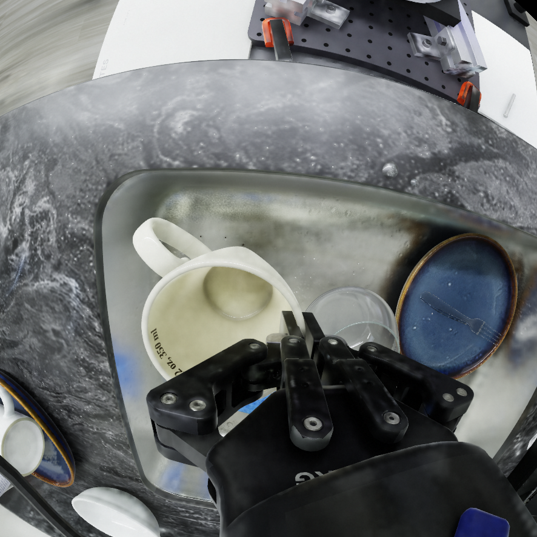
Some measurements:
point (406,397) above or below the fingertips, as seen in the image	Below.
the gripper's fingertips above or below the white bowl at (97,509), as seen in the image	Above.
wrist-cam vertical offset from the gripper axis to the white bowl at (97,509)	34.6 centimetres down.
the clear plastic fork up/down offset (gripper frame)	6.7 centimetres down.
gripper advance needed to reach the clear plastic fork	12.1 centimetres.
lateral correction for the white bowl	Left.
